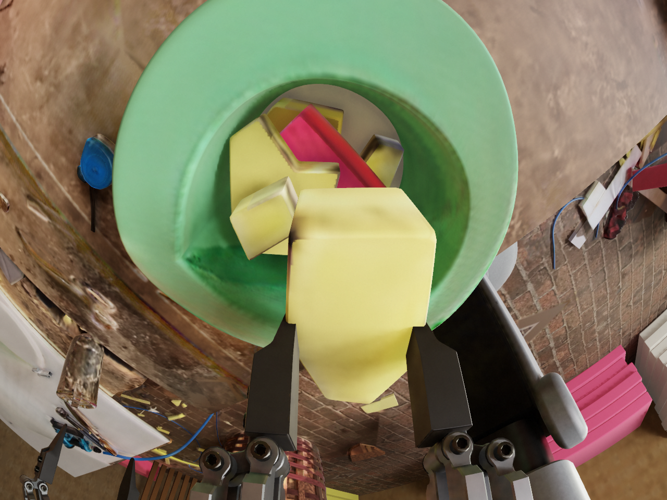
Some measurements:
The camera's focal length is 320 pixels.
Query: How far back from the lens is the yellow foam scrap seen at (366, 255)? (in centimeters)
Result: About 8.9 cm.
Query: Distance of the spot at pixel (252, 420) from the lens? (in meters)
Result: The spot at pixel (252, 420) sits about 0.076 m away.
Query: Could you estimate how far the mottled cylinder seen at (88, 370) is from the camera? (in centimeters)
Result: I'd say 40.7 cm.
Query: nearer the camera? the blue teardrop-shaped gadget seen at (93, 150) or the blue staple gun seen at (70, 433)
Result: The blue teardrop-shaped gadget, by the look of it.
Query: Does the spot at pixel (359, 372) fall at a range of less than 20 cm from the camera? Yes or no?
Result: Yes.
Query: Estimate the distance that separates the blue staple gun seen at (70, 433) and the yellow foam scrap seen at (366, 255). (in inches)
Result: Best guess: 46.8 in.
